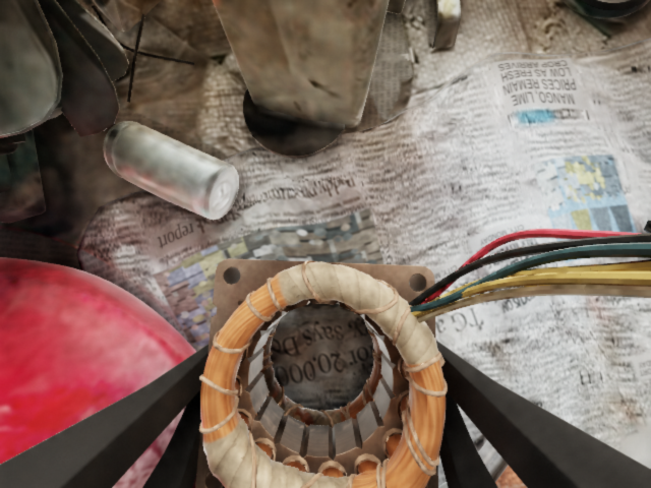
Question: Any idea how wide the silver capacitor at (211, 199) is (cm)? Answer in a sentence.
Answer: The physical width of the silver capacitor at (211, 199) comes out to 2.6 centimeters.

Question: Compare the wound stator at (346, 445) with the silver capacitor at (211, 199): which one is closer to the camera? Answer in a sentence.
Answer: In the comparison between the wound stator at (346, 445) and the silver capacitor at (211, 199), the closer to the camera is the wound stator.

